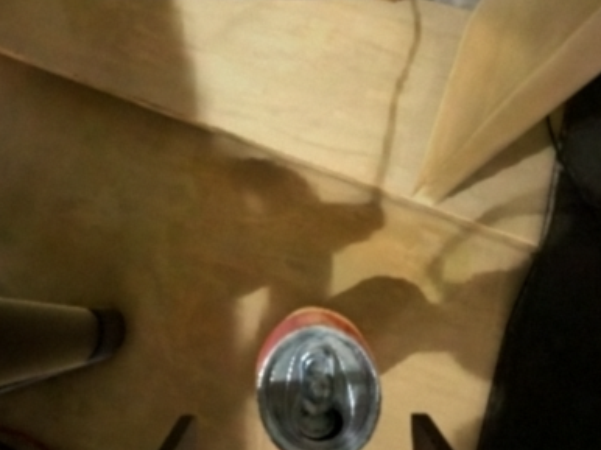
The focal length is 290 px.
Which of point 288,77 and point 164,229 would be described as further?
point 288,77

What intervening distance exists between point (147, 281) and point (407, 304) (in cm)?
23.2

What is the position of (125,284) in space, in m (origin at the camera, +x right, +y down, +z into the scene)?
(-0.158, 0.052, 0.260)

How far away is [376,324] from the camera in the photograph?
250mm

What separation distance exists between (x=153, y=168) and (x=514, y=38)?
30.7 cm

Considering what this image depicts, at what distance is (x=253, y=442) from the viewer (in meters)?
0.229

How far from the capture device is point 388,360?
0.243 meters

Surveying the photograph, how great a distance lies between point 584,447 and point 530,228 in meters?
0.167

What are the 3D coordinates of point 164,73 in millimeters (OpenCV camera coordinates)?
(-150, -166, 304)

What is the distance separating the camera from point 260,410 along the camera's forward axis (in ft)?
0.422

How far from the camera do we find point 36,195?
0.283 meters

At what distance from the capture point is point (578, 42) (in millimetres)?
103

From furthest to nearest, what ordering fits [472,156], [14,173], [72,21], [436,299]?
[72,21]
[14,173]
[436,299]
[472,156]

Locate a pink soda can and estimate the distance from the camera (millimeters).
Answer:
(310, 421), 130 millimeters

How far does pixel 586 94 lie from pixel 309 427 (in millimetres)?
401

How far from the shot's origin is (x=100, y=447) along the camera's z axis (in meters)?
0.229

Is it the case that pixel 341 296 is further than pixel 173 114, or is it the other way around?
pixel 173 114

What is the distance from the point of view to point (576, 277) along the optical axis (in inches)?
9.47
